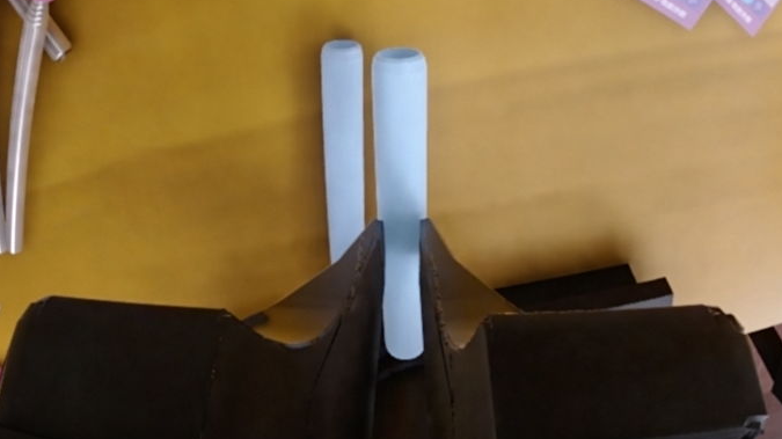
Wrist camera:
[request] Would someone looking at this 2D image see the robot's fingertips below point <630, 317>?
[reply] no
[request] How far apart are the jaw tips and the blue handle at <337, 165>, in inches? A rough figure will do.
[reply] 2
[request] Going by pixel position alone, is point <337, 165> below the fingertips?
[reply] no
